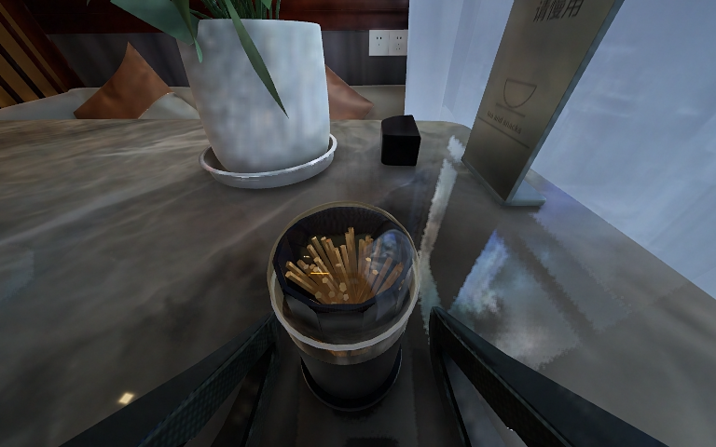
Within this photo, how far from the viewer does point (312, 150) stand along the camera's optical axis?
22.5cm

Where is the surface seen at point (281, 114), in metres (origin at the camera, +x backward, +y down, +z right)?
(-0.188, -0.099, -0.069)

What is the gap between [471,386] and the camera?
0.074 m

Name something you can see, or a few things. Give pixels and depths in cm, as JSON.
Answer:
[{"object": "tabletop sign", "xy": [526, 51], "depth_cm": 15.9}, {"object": "plant pot saucer", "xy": [215, 167], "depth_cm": 24.8}, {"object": "small black box", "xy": [395, 134], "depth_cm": 23.5}, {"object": "toothpick holder", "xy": [351, 395], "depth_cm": 7.8}]

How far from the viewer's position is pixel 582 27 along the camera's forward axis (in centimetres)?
11.9

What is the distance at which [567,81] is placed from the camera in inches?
5.01

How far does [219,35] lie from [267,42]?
0.107ft

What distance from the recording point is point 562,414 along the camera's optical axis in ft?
0.129

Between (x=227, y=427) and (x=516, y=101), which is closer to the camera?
(x=227, y=427)

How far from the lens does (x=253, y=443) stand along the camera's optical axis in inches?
2.62

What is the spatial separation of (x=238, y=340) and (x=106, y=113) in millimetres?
1415

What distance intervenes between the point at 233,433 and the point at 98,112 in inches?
57.44

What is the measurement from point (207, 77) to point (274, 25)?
0.223 feet

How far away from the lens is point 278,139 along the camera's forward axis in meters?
0.197

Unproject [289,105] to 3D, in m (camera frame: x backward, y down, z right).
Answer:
(-0.188, -0.106, -0.062)

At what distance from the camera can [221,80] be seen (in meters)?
0.168

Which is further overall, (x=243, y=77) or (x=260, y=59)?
(x=243, y=77)

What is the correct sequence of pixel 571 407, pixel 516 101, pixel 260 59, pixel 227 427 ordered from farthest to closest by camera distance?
1. pixel 516 101
2. pixel 260 59
3. pixel 227 427
4. pixel 571 407
